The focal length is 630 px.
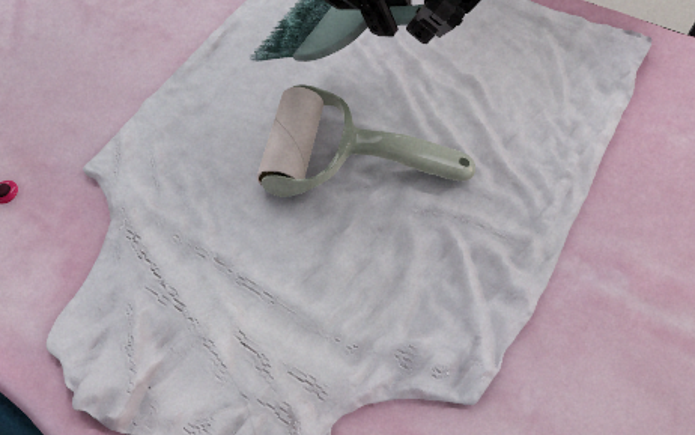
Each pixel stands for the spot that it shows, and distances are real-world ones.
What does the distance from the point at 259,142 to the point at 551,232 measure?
0.970ft

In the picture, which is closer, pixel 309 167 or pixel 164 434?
pixel 164 434

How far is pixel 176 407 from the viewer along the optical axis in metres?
0.524

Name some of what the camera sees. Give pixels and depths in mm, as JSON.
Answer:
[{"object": "green lint roller", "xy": [300, 136], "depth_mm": 600}]

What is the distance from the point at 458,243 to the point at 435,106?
6.30 inches

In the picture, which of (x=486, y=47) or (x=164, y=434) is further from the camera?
(x=486, y=47)

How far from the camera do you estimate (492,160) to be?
626mm

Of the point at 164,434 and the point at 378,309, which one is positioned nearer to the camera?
the point at 164,434

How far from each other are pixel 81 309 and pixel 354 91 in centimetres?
34.7

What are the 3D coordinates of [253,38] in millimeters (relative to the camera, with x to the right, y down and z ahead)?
(-111, -211, 720)

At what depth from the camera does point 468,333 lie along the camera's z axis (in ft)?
1.794

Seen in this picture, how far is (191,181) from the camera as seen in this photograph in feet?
2.064

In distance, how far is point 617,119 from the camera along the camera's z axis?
2.116ft

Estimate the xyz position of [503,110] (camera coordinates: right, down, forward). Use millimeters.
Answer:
(159, -112, 655)

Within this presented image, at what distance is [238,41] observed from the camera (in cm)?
71.6

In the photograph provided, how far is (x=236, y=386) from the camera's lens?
53.6 centimetres

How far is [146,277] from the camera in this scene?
1.904ft

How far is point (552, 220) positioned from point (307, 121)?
24.6 centimetres
